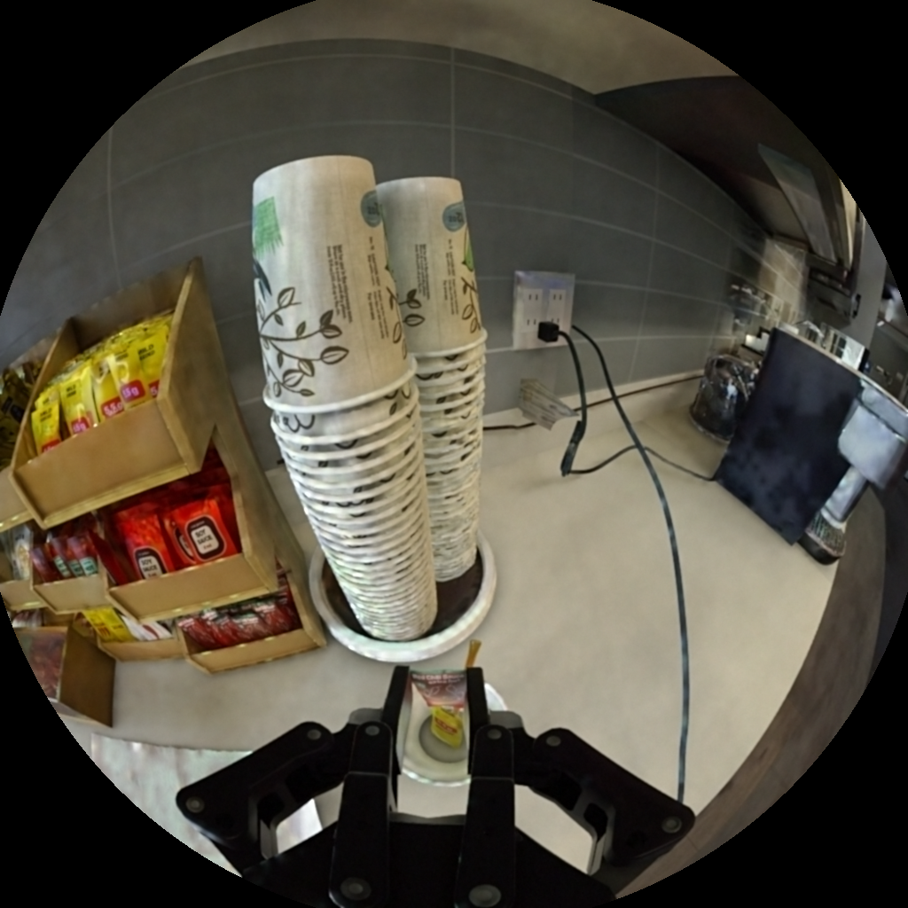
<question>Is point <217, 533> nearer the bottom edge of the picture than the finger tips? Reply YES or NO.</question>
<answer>NO.</answer>
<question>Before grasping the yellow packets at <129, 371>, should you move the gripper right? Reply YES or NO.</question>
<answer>NO</answer>
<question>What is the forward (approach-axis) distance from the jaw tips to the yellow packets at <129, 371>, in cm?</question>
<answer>Along the gripper's pointing direction, the yellow packets at <129, 371> lies ahead of the fingertips by 0.9 centimetres.</answer>
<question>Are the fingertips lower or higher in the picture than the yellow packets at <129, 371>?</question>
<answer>In the picture, the fingertips appear lower than the yellow packets at <129, 371>.</answer>
